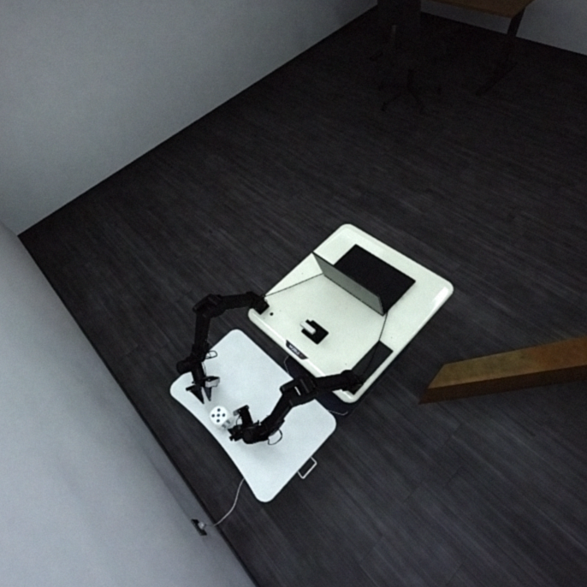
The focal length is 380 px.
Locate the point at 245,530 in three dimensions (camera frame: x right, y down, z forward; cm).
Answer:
(-26.9, 130.7, 205.7)

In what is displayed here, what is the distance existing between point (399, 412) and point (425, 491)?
438 mm

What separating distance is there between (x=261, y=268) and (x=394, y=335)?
1.491 metres

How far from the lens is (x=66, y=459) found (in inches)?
46.10

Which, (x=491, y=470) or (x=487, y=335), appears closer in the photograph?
(x=491, y=470)

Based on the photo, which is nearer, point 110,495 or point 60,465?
point 60,465

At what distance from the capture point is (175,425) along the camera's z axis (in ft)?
7.904

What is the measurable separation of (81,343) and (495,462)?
265.2 cm

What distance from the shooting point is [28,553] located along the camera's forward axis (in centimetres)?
74.9

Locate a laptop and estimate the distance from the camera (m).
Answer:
(380,283), 1.904 m

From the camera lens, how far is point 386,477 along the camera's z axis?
2126 mm

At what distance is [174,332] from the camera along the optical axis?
2.785 meters

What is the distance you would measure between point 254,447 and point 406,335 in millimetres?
856

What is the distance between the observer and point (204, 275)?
3041 millimetres

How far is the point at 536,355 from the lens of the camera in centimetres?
209.7

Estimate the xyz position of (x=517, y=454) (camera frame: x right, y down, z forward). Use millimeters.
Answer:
(1229, 891, 2118)

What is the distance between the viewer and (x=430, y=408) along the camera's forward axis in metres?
2.298
